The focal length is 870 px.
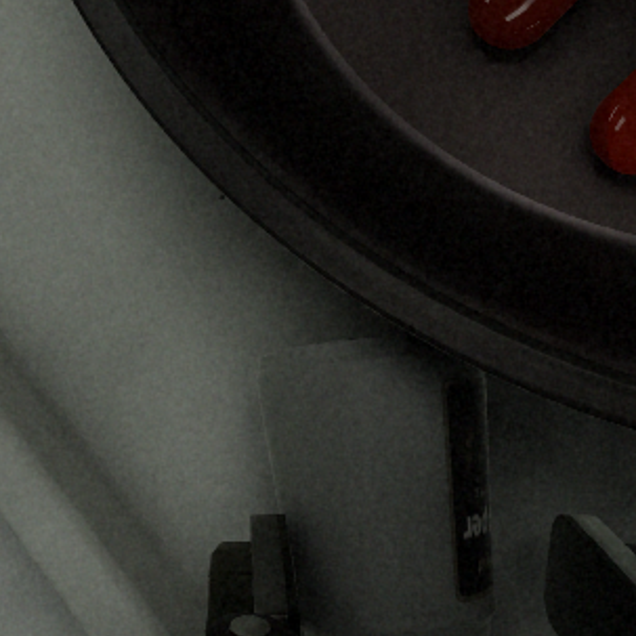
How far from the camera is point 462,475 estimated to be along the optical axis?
152 mm

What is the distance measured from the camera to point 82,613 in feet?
0.520

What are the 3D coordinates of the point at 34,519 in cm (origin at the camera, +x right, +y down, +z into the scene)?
(-5.5, 3.9, 16.2)

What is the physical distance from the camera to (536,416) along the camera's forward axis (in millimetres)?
187

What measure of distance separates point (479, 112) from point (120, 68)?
0.278ft

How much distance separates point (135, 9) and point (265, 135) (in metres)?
0.035

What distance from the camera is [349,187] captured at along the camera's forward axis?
17.8 centimetres

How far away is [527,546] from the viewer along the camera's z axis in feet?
0.598

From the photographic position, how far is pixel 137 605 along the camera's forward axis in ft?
0.523

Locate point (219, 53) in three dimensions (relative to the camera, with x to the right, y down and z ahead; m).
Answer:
(-0.021, -0.054, 0.181)

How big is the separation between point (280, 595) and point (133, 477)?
69 mm

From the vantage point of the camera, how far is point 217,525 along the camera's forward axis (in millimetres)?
184

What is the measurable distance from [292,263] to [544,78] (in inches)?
2.61

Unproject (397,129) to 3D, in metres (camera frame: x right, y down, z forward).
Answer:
(0.017, -0.041, 0.194)

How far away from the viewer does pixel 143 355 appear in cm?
19.1

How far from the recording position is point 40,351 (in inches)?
7.54
